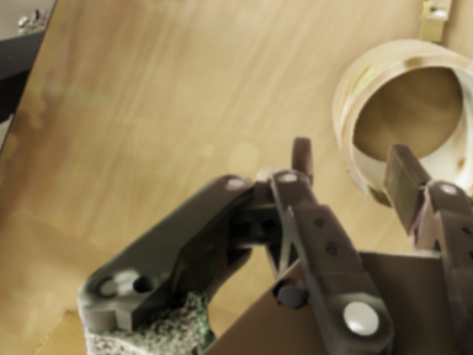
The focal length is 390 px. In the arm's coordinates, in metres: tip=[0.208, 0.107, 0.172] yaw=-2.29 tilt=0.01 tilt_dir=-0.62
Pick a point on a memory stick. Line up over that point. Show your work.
Memory stick: at (431, 19)
Where the gripper would land: (329, 103)
Error right in the image ~ 0.051 m
Error up in the image ~ 0.058 m
Image right, in the arm's axes = (cos(yaw), sin(yaw)) = (cos(-2.29), sin(-2.29)) = (-0.659, -0.752)
Image up, in the arm's axes = (-sin(yaw), cos(yaw)) = (0.752, -0.659)
Move = error right * image right + error up * image up = 0.051 * (-0.659, -0.752) + 0.058 * (0.752, -0.659) = (0.010, -0.077) m
Target = tip + move = (0.208, 0.107) + (0.010, -0.077) = (0.218, 0.030) m
Distance to move = sqrt(0.010**2 + (-0.077)**2) = 0.078 m
Already lined up (within 0.02 m)? 0.078 >= 0.02, so no
